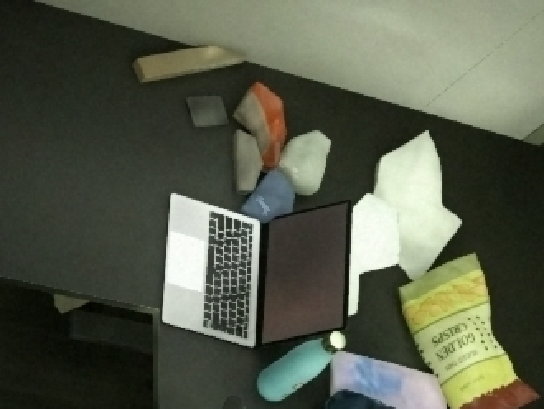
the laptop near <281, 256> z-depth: 4.30 meters
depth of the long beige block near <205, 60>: 4.41 meters
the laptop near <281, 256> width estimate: 0.37 meters
